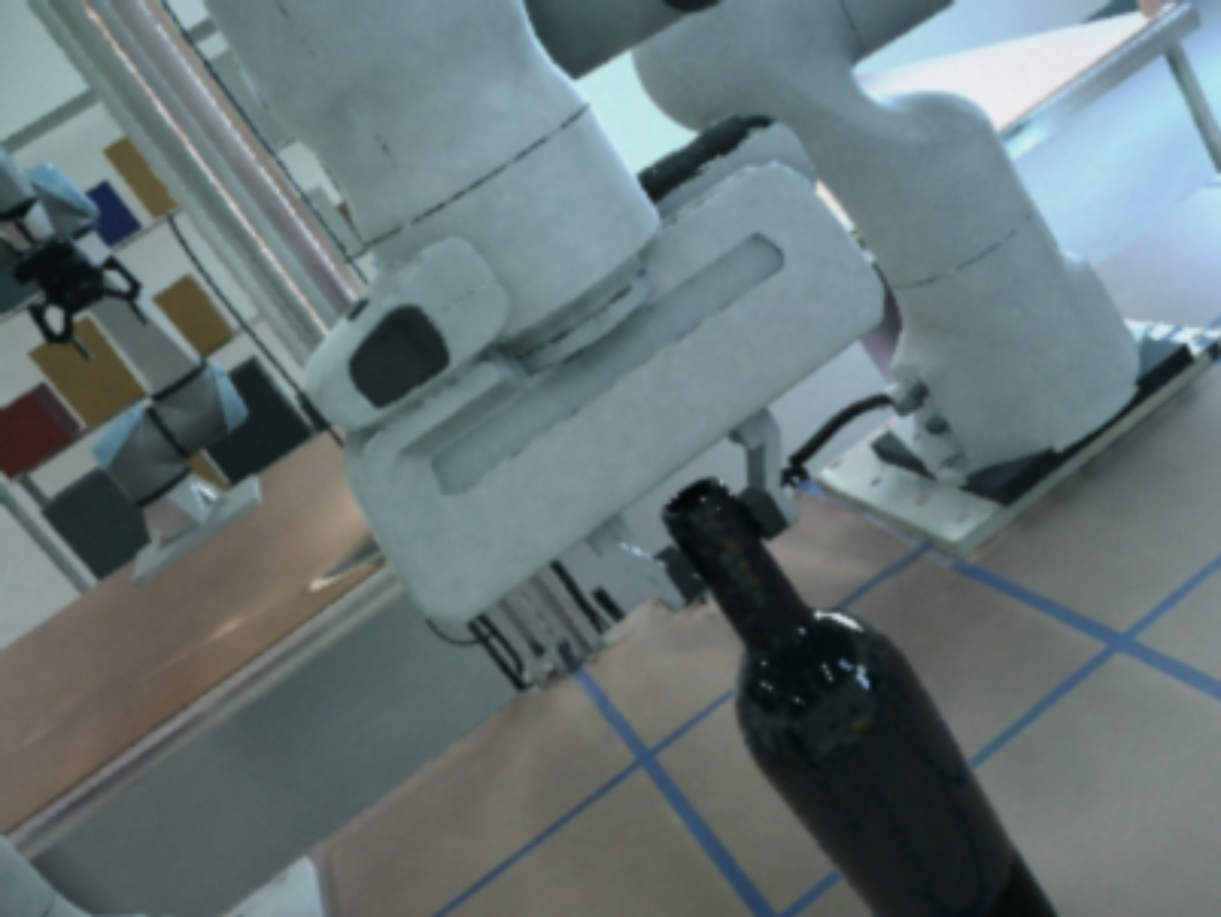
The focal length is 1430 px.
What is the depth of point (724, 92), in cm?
87.1
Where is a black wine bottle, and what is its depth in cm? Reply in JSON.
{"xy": [882, 766], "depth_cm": 52.9}
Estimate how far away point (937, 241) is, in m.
0.910
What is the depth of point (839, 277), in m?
0.510
